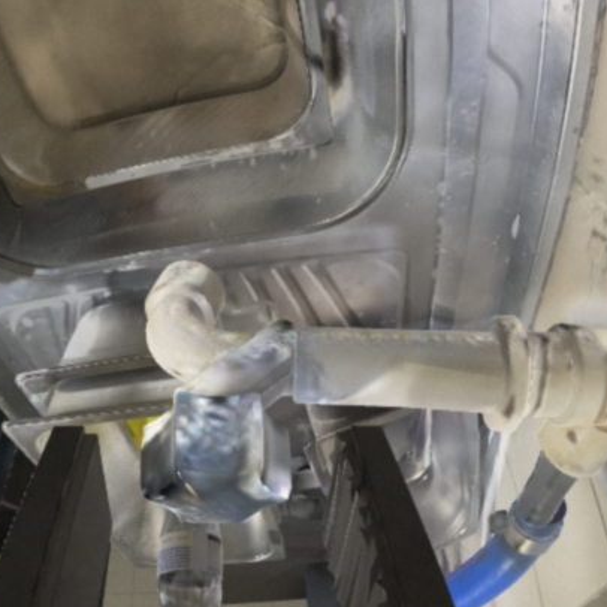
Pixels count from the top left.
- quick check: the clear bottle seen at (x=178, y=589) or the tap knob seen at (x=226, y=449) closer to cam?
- the tap knob
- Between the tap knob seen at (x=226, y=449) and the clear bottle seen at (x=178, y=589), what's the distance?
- 43.1 cm
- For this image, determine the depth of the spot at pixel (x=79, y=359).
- 40.8 cm
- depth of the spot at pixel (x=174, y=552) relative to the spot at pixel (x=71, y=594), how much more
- 40.7 cm
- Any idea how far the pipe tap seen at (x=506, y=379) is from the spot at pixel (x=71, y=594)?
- 10.3 cm
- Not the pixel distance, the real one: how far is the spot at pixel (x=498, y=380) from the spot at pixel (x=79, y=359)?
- 35.5 cm
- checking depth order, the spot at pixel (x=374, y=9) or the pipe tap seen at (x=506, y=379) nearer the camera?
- the pipe tap seen at (x=506, y=379)
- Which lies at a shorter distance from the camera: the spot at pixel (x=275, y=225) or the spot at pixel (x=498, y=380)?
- the spot at pixel (x=498, y=380)
